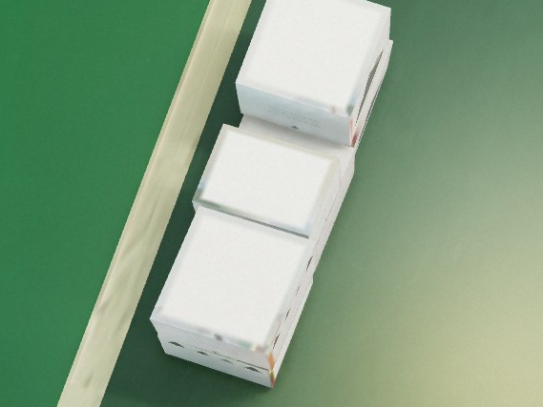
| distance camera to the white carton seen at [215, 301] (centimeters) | 221 |
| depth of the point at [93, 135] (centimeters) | 247 |
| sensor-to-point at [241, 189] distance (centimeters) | 223 |
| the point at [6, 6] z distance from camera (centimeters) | 249 |
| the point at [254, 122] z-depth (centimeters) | 235 |
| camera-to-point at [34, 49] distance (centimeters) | 248 |
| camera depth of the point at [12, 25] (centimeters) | 249 |
